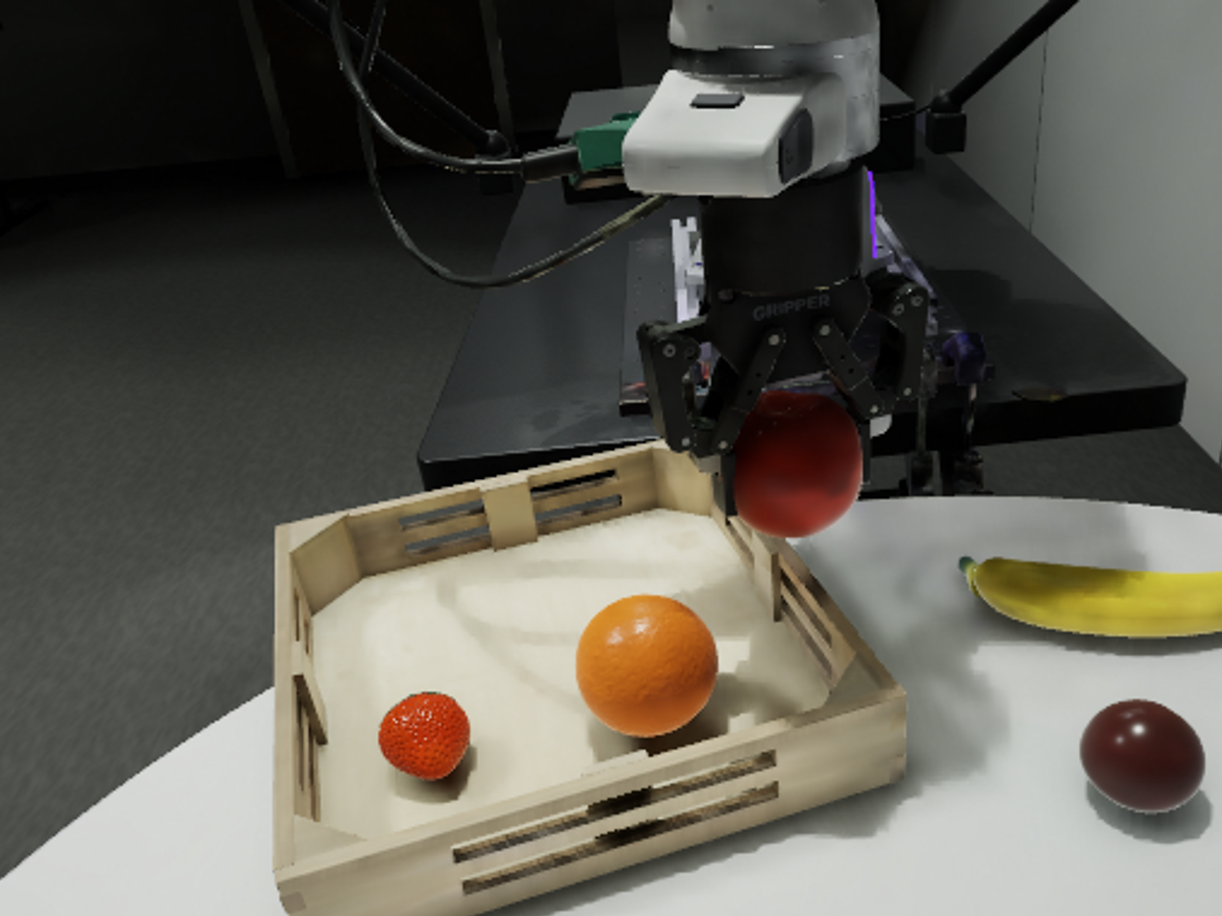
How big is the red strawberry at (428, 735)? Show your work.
Actual size: about 4.3 cm
Opposite edges: (378, 735), (469, 735)
Size in the image = 469 - 378 = 91 px
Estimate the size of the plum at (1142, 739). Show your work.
Actual size: about 5.0 cm
Opposite edges: (1142, 699), (1142, 812)
Size in the image = 812 - 699 = 113 px
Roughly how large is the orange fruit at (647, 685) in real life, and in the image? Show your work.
Actual size: about 7.0 cm
Opposite edges: (647, 592), (647, 737)
Size in the image = 737 - 592 = 145 px
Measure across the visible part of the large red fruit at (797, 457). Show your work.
Actual size: about 7.3 cm
Opposite edges: (797, 393), (797, 537)
Size in the image = 537 - 393 = 144 px
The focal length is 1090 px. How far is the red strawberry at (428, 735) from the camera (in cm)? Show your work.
Distance = focal length * actual size / size in the image = 1090 * 4.3 / 91 = 51.5 cm
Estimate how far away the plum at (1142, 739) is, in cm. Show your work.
Distance = focal length * actual size / size in the image = 1090 * 5.0 / 113 = 48.2 cm
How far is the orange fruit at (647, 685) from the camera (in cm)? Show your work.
Distance = focal length * actual size / size in the image = 1090 * 7.0 / 145 = 52.6 cm
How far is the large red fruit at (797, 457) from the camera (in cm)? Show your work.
Distance = focal length * actual size / size in the image = 1090 * 7.3 / 144 = 55.3 cm
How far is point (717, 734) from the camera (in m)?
0.558
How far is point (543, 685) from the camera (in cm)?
60.0
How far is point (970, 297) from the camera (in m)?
1.050
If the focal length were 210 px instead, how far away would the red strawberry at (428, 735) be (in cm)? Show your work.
Distance = focal length * actual size / size in the image = 210 * 4.3 / 91 = 9.9 cm
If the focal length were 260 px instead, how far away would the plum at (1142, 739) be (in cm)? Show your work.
Distance = focal length * actual size / size in the image = 260 * 5.0 / 113 = 11.5 cm
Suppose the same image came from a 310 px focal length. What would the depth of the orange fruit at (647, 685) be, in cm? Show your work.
Distance = focal length * actual size / size in the image = 310 * 7.0 / 145 = 15.0 cm
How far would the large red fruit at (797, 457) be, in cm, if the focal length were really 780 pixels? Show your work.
Distance = focal length * actual size / size in the image = 780 * 7.3 / 144 = 39.5 cm
